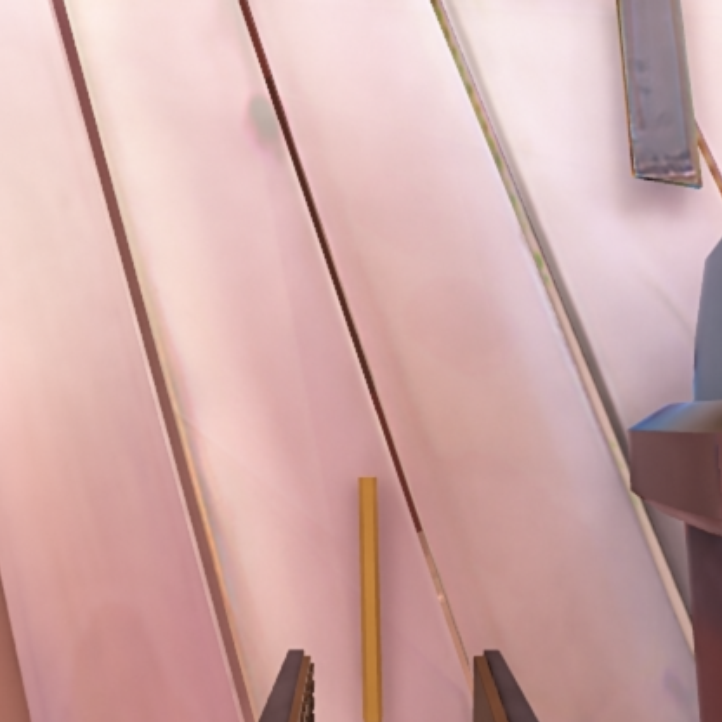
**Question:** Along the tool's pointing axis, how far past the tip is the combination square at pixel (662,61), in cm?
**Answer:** Around 6.6 cm forward.

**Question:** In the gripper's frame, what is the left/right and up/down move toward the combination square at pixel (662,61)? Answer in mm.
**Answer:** It's 103 mm to the right and 202 mm up in the gripper's frame.

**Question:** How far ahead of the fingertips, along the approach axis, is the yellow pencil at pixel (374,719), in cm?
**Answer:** Roughly 1.8 cm.

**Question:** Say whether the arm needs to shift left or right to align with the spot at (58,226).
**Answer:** I'd say left.

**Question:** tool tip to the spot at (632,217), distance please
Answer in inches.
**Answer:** Distance is 7.1 in.

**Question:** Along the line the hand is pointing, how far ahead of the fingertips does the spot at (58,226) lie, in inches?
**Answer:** Looks like 2.7 in.

